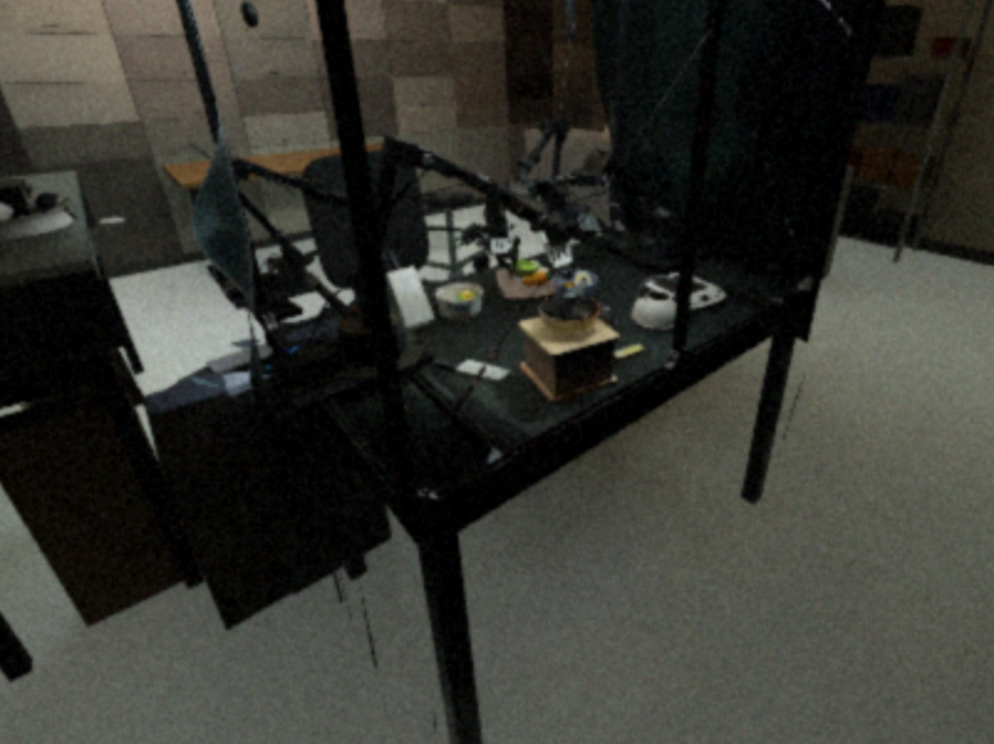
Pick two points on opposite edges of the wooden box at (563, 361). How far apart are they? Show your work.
Actual span: about 17.5 cm
Edge pixels: (525, 360), (611, 363)
Span in pixels = sqrt((611 - 525)^2 + (363 - 360)^2) = 86 px
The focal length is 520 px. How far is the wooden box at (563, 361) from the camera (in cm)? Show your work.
Depth = focal length * actual span / span in pixels = 520 * 17.5 / 86 = 105.8 cm
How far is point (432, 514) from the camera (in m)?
0.749
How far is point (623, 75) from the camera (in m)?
1.740
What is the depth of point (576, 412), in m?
0.964
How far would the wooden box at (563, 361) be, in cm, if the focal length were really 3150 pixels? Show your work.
Depth = focal length * actual span / span in pixels = 3150 * 17.5 / 86 = 641.0 cm
